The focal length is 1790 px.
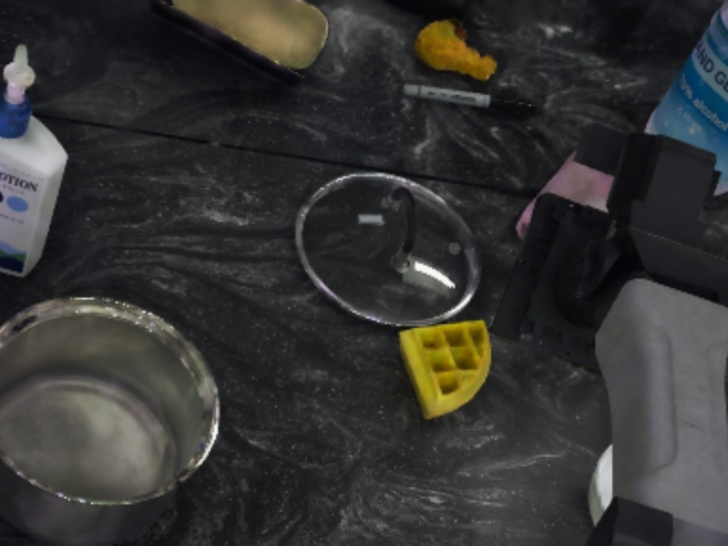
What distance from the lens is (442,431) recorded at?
1.483 meters

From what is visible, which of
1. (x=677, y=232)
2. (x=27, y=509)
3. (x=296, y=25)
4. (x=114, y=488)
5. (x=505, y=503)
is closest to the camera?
(x=677, y=232)

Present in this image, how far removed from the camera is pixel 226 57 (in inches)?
65.47

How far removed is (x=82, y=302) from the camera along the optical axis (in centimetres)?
133.7

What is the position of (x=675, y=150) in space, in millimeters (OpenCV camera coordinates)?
(186, -73, 1064)

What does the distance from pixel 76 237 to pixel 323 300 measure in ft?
0.703

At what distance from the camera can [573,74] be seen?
1.791 m

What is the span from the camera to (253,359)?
1469 millimetres

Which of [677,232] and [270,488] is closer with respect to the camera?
[677,232]

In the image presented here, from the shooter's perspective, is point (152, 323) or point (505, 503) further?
point (505, 503)

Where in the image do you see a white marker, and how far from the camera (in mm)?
(412, 90), 1697 mm

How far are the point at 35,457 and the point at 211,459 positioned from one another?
13.8 cm

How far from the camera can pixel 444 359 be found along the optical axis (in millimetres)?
1490

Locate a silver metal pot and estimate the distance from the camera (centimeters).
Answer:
(88, 395), 139.9 centimeters

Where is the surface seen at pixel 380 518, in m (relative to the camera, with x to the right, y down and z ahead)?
(0.013, 0.194, 1.414)

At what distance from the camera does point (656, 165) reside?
1.062 meters

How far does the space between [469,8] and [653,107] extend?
21.0 centimetres

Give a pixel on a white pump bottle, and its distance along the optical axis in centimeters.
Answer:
[2, 192], 136.5 centimeters

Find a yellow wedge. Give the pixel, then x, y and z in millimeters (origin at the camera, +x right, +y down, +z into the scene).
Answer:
[440, 370], at (64, 81, 1489)

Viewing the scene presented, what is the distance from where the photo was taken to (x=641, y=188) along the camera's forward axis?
1.076 metres

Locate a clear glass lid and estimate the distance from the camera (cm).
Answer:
(366,232), 154.8 cm

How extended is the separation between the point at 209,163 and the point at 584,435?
15.93 inches
